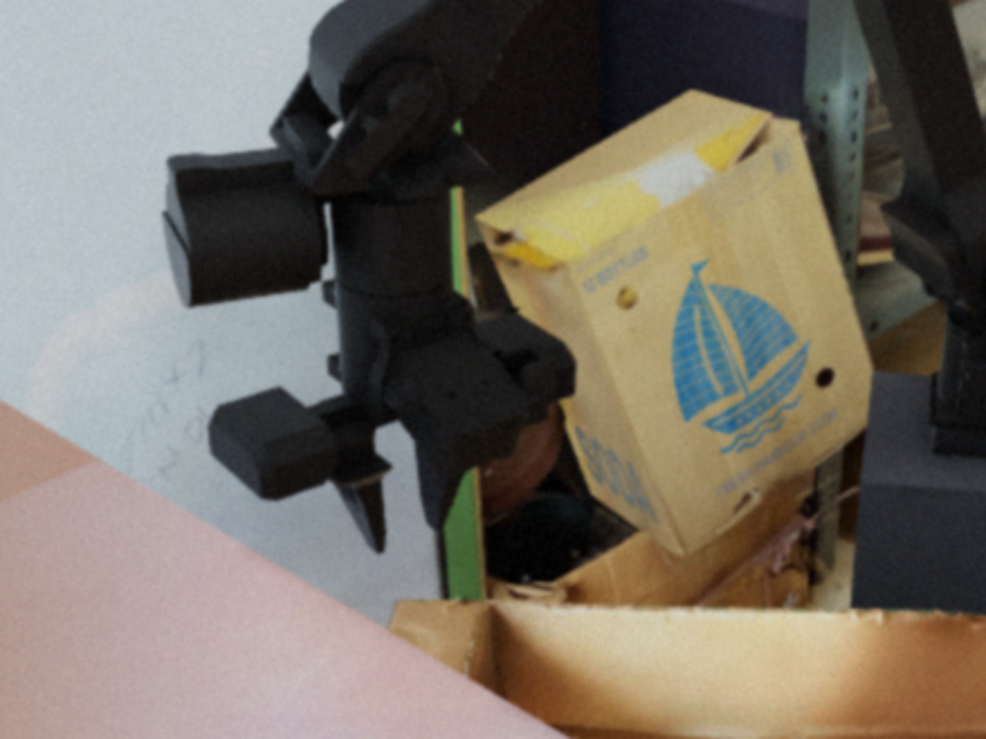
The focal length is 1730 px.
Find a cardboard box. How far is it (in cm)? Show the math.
Position in the image: (652, 277)
Opposite edges: (619, 130), (774, 496)
Span in pixels = √((774 − 619)² + (496 − 130)²) = 397 px
Actual span ≈ 31.8 cm
Depth = focal length × actual span ÷ span in pixels = 1730 × 31.8 ÷ 397 = 138.6 cm
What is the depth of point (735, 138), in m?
1.31
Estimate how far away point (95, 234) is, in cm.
94.9
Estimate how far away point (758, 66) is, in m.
1.48
